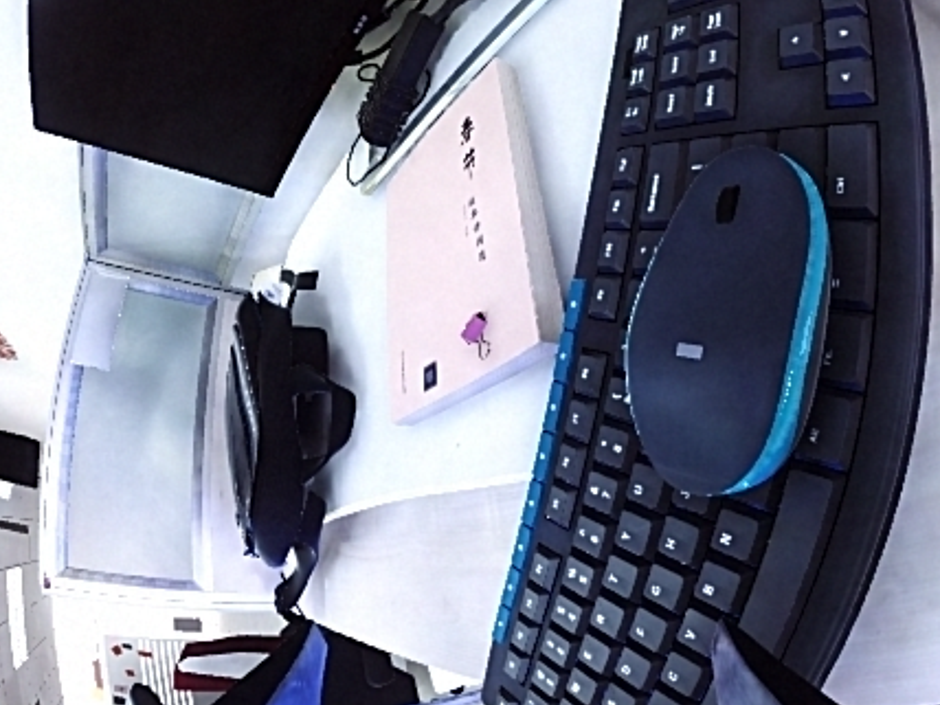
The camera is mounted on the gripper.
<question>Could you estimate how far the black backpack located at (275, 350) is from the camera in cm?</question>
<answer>~46.5 centimetres.</answer>
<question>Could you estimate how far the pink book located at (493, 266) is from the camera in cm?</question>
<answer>~26.8 centimetres.</answer>
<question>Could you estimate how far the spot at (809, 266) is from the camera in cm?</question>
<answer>~11.2 centimetres.</answer>
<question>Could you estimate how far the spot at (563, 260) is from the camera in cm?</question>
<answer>~25.4 centimetres.</answer>
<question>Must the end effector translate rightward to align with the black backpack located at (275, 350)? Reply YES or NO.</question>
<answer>NO.</answer>
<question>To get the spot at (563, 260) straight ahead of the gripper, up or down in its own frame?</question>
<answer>Up.</answer>
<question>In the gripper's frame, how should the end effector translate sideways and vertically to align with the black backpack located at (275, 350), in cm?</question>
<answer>23.3 centimetres to the left / 7.4 centimetres down.</answer>
